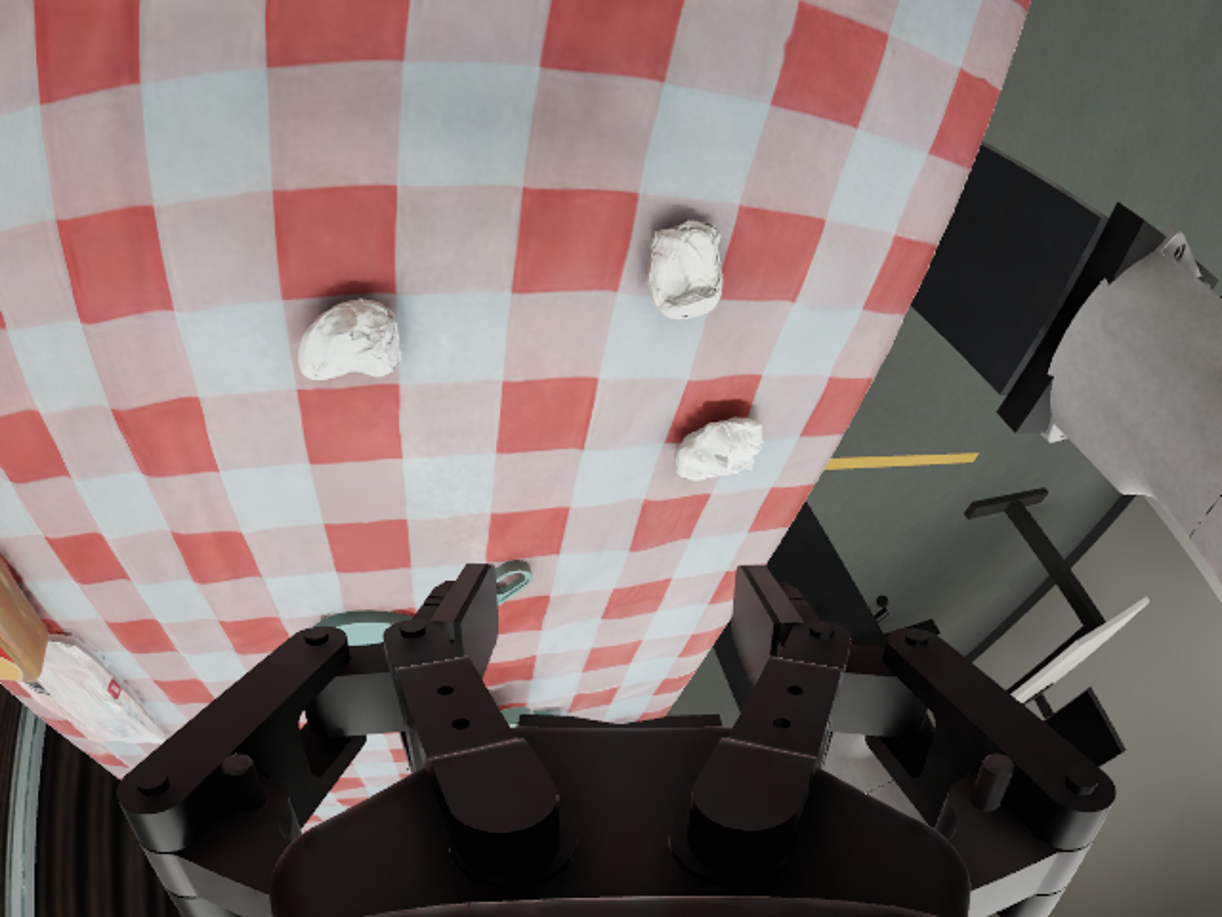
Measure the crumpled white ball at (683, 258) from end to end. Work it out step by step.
Real span ≈ 3.4 cm
Endpoints: (683, 223), (683, 319)
Span in pixels = 319 − 223 = 96 px
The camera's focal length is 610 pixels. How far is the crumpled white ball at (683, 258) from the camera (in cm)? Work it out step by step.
Distance = focal length × real span ÷ span in pixels = 610 × 3.4 ÷ 96 = 21.6 cm
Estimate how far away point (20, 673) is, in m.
0.218
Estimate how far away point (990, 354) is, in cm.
35.9
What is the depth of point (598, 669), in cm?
45.9
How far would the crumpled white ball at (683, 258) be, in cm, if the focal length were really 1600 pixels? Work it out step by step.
Distance = focal length × real span ÷ span in pixels = 1600 × 3.4 ÷ 96 = 56.7 cm
